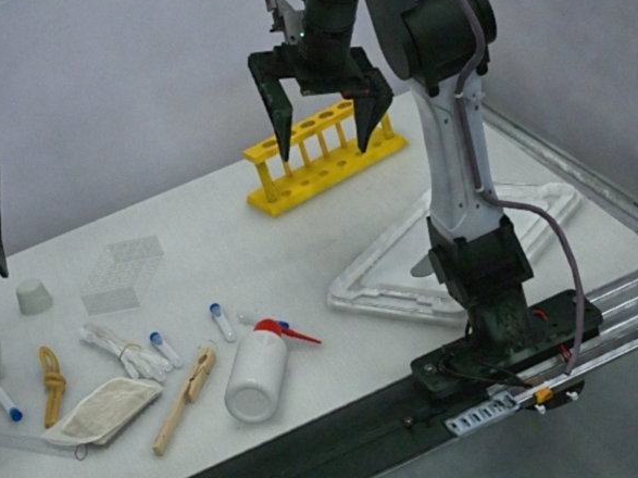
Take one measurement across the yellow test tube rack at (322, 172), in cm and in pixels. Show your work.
Physical span ≈ 10.0 cm
Edge pixels: (300, 122), (333, 184)
Span in the image = √((333 - 300)² + (184 - 122)²) = 70 px
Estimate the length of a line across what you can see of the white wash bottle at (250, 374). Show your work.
Physical span ≈ 5.6 cm
Edge pixels: (231, 370), (282, 383)
Span in the image = √((282 - 231)² + (383 - 370)²) = 53 px
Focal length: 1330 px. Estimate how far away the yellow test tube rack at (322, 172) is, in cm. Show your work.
Distance = focal length · physical span / span in the image = 1330 · 10.0 / 70 = 190.0 cm
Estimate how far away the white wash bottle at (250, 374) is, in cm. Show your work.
Distance = focal length · physical span / span in the image = 1330 · 5.6 / 53 = 140.5 cm
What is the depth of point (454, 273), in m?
1.32
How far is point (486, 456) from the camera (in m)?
1.25
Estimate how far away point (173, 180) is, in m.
2.07
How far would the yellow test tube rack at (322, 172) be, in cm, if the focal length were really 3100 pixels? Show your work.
Distance = focal length · physical span / span in the image = 3100 · 10.0 / 70 = 442.9 cm
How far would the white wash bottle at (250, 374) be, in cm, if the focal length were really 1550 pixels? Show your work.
Distance = focal length · physical span / span in the image = 1550 · 5.6 / 53 = 163.8 cm
